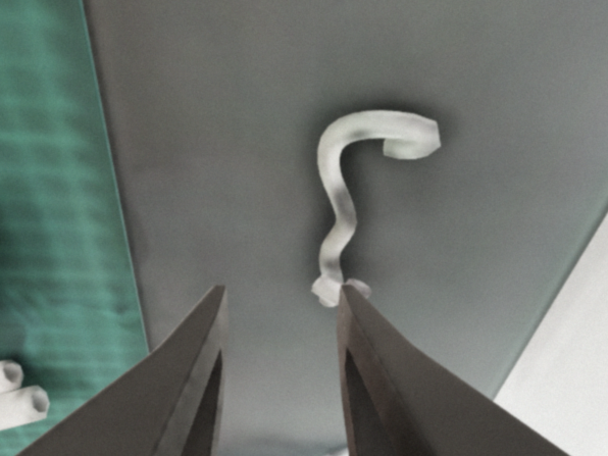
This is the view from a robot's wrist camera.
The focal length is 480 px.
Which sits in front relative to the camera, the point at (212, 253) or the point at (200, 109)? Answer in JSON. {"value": "point at (200, 109)"}
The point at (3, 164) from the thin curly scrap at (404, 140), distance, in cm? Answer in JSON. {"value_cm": 10.4}
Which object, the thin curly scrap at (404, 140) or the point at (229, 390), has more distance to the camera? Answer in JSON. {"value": "point at (229, 390)"}
